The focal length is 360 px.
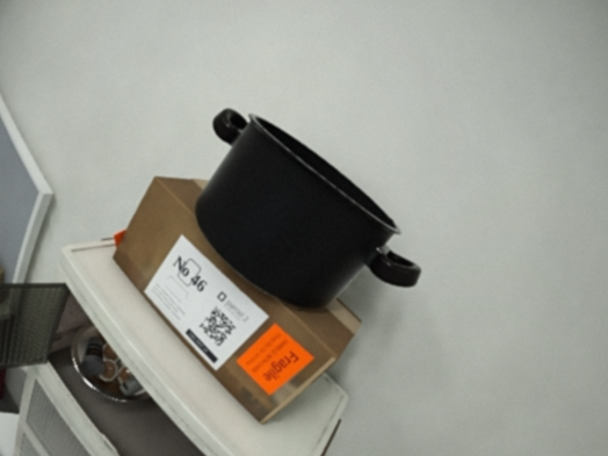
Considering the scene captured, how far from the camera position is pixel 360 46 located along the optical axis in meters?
0.60

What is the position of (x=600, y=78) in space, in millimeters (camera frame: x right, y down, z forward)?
(534, -285, 451)

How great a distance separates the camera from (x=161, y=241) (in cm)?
44.9

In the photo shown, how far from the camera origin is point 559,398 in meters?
0.49

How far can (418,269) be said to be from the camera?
404 mm

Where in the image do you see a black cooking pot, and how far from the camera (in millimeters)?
(263,231), 359 millimeters

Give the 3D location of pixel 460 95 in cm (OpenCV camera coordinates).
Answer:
(26.9, -23.1, 54.9)

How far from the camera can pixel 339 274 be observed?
39.6 cm

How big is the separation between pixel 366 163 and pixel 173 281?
37.4cm

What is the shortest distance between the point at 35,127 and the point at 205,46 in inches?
30.57

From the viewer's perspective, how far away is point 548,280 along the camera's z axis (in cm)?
50.4

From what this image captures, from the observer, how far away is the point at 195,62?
73.0 cm

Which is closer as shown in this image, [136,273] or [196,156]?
[136,273]

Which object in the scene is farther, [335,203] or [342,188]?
[342,188]

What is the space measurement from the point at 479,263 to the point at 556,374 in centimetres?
25.8

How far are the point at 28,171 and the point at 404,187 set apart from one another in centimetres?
109.3

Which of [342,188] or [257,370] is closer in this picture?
[257,370]

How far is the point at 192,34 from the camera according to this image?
0.73 metres
